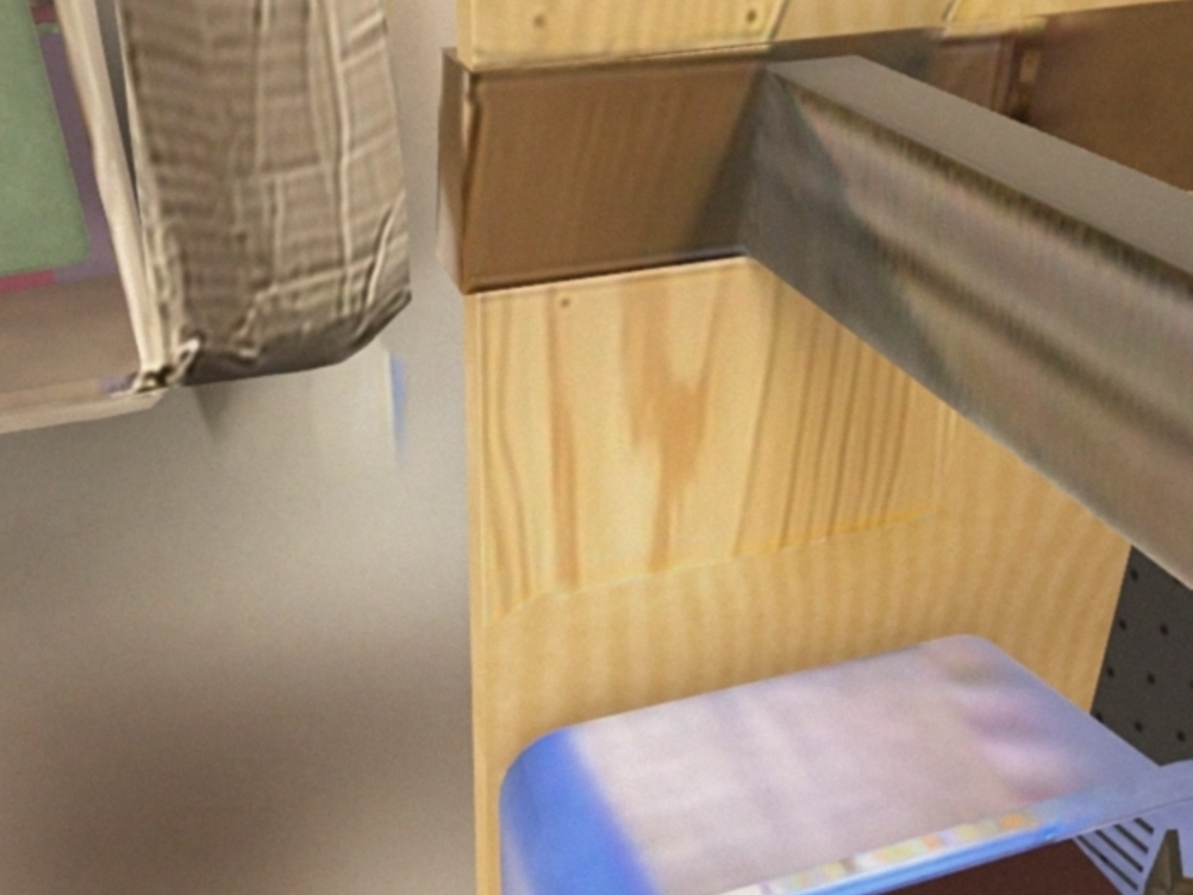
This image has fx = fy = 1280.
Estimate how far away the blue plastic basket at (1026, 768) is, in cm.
42.5
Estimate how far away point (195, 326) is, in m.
0.410
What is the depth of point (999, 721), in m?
0.447
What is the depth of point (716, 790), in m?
0.419
